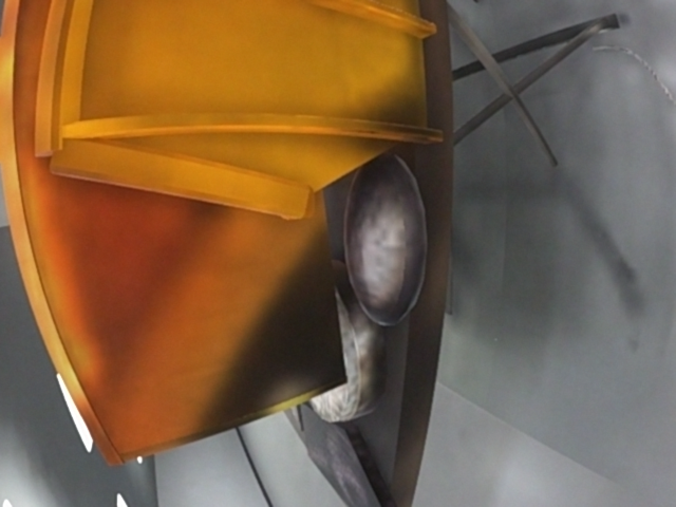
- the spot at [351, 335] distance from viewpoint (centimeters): 20.2
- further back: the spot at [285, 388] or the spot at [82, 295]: spot at [285, 388]
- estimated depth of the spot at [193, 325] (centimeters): 10.9
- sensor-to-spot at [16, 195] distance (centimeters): 6.9
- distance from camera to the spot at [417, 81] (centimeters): 14.6
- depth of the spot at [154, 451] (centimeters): 10.1
